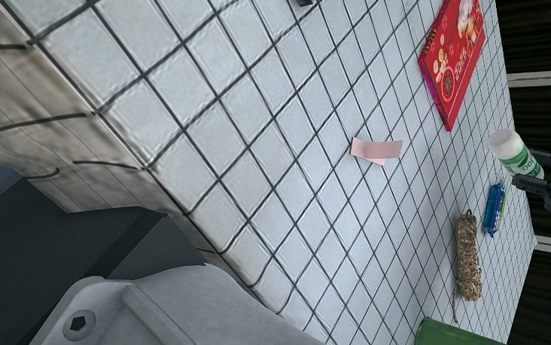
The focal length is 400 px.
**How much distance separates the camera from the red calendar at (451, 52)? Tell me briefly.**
572 millimetres, roughly.

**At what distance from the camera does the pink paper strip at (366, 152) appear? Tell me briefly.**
Estimated at 433 millimetres.

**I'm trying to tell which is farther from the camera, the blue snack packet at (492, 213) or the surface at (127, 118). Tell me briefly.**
The farther one is the blue snack packet at (492, 213).

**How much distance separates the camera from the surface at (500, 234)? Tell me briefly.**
That's 896 millimetres.

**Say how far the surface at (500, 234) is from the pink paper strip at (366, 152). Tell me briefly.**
About 638 millimetres, straight-line.

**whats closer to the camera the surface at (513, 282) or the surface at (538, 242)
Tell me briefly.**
The surface at (513, 282) is the nearer one.

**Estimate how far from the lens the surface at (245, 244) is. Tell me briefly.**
The camera is 323 millimetres from the surface at (245, 244).

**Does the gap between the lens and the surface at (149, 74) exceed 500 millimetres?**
Nope

